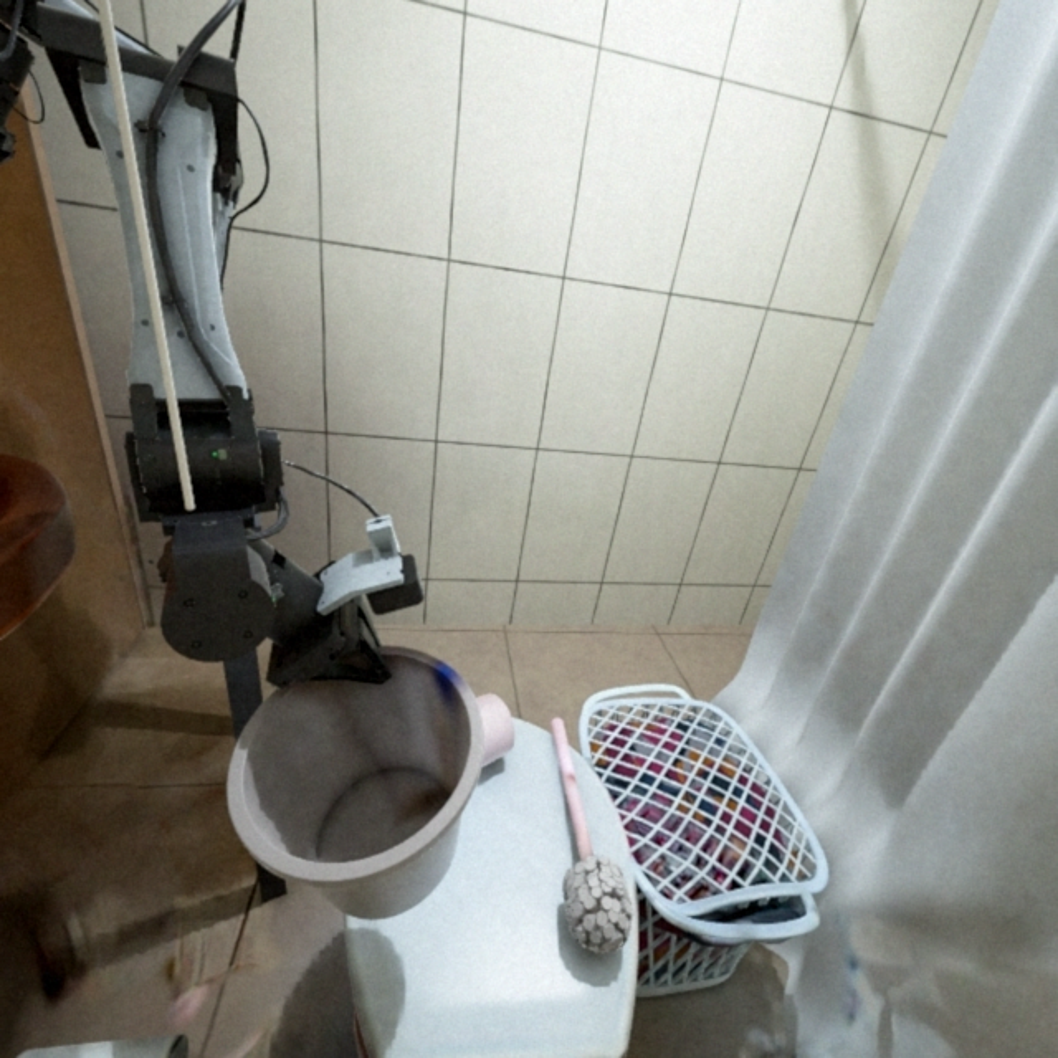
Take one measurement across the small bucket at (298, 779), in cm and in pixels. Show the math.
Real span ≈ 18.3 cm
Edge pixels: (316, 890), (393, 646)
Span in pixels = sqrt((393 - 316)^2 + (890 - 646)^2) = 256 px
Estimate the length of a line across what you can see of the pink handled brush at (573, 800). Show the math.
Real span ≈ 34.0 cm
Edge pixels: (555, 719), (609, 952)
Span in pixels = sqrt((609 - 555)^2 + (952 - 719)^2) = 239 px
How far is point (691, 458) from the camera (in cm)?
163.8
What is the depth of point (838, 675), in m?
0.955
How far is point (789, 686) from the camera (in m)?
1.090
